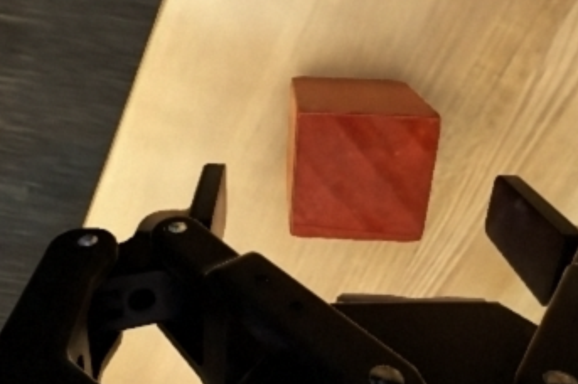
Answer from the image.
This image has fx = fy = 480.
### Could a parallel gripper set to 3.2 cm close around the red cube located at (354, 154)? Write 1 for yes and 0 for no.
0

